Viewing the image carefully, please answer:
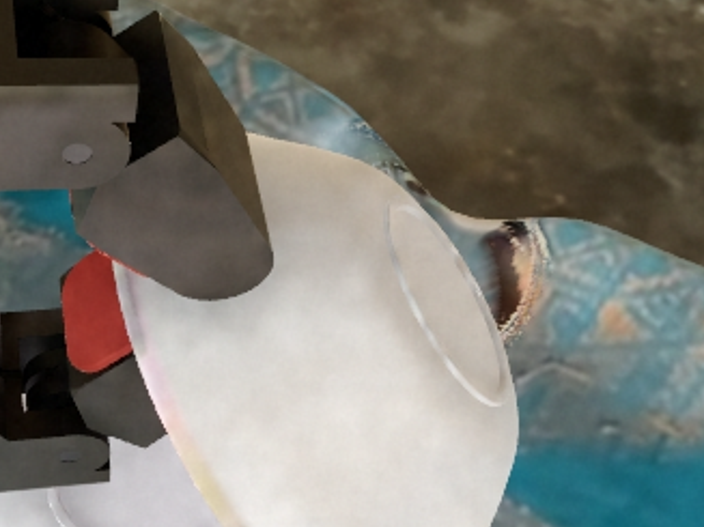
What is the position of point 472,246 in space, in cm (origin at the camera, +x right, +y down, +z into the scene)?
(4.3, -0.6, 50.3)

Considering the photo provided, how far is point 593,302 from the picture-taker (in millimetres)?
476

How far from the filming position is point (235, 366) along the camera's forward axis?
316 millimetres

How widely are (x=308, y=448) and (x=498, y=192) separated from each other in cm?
82.5

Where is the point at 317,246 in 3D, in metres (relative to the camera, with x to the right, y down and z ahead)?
(-0.008, -0.004, 0.335)

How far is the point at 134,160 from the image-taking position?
27.7 centimetres

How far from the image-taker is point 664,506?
1.483 feet

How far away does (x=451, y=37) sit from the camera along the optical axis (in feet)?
3.999

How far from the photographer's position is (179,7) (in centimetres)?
122.9

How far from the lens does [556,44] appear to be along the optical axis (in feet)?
3.997

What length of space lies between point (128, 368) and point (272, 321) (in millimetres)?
40

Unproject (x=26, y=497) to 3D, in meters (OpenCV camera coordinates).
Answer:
(-0.094, 0.068, 0.395)

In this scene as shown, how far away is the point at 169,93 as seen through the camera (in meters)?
0.281

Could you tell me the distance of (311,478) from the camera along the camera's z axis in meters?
0.319
